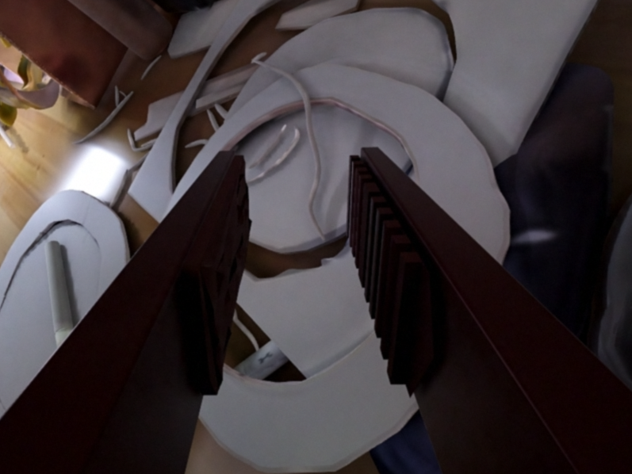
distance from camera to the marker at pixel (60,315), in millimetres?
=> Approx. 344 mm
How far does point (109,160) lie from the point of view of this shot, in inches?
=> Approx. 16 in
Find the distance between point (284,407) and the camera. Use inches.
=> Approx. 8 in
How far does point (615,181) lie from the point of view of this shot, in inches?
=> Approx. 8 in
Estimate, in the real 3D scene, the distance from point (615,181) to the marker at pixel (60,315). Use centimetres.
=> Approx. 46 cm
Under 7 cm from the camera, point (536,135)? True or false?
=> False
